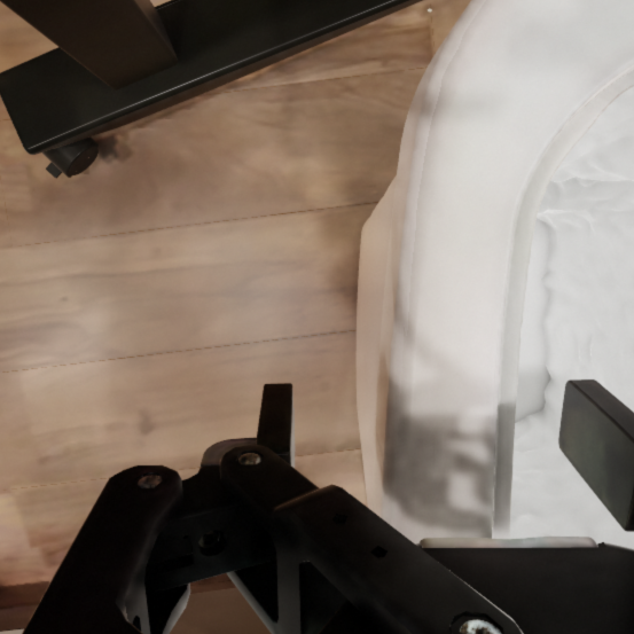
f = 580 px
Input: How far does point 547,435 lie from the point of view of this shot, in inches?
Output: Looks like 26.2 in.
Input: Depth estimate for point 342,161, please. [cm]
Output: It's about 68.9 cm away.
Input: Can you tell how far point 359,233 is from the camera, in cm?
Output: 70.0 cm, roughly.
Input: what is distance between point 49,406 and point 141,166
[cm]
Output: 31.8 cm
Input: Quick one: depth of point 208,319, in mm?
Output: 710 mm, roughly.
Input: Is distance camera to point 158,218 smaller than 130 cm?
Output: Yes
